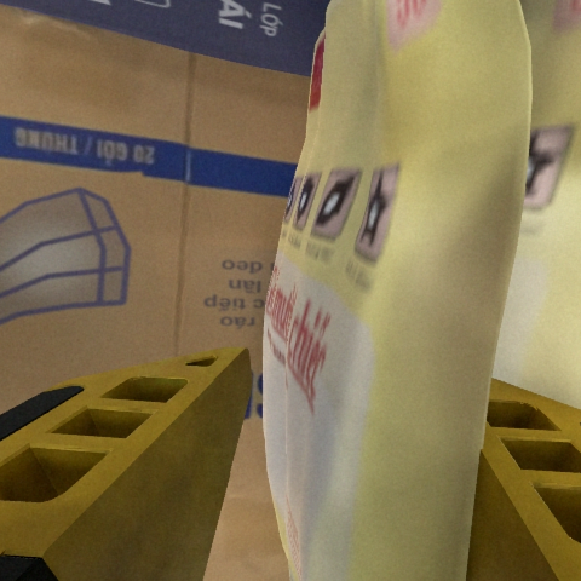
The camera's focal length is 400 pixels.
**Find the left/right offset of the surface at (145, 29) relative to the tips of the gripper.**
left 8.6 cm

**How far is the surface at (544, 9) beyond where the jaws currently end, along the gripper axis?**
roughly 3.7 cm

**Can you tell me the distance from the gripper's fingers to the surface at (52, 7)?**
roughly 18.5 cm

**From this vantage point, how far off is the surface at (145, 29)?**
roughly 16.6 cm

